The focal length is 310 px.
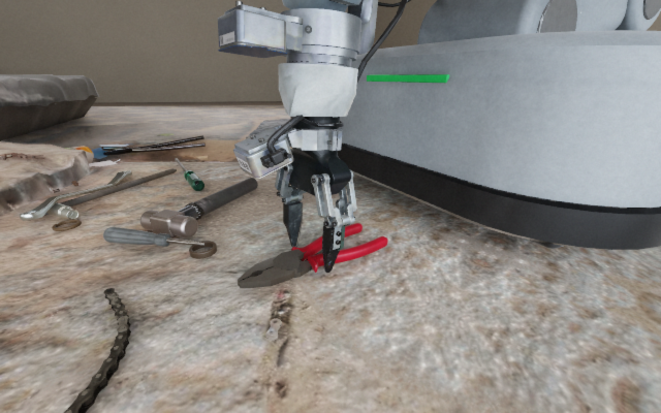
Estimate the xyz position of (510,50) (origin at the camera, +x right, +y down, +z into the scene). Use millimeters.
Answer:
(188, -163, 320)

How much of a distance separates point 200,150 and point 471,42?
1.071 metres

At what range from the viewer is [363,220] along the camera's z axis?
1.619ft

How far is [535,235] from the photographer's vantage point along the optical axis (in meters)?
0.334

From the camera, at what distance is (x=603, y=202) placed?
1.007ft

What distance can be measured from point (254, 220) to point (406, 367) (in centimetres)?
31.0

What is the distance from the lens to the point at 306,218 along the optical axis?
0.491 m

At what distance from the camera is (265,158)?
262mm

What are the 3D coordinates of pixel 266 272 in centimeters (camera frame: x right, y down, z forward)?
(-6.7, 6.9, 32.5)

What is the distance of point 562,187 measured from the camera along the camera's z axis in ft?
1.026

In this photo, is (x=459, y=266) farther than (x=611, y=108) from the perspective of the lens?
Yes

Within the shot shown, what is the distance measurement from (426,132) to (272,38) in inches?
9.94

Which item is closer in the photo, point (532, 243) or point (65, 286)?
point (65, 286)

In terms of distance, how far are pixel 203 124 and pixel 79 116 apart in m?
0.683

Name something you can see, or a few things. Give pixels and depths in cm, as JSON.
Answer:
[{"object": "green handled screwdriver", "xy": [193, 181], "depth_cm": 58.6}, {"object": "chrome ring spanner", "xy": [50, 202], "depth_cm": 47.3}, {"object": "red handled pliers", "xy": [266, 277], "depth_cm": 31.9}, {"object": "dark metal bicycle chain", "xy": [92, 392], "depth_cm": 20.3}, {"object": "hammer", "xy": [186, 226], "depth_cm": 40.8}]

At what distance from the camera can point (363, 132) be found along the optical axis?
0.532m

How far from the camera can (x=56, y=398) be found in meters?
0.210

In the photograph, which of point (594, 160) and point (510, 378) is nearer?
point (510, 378)
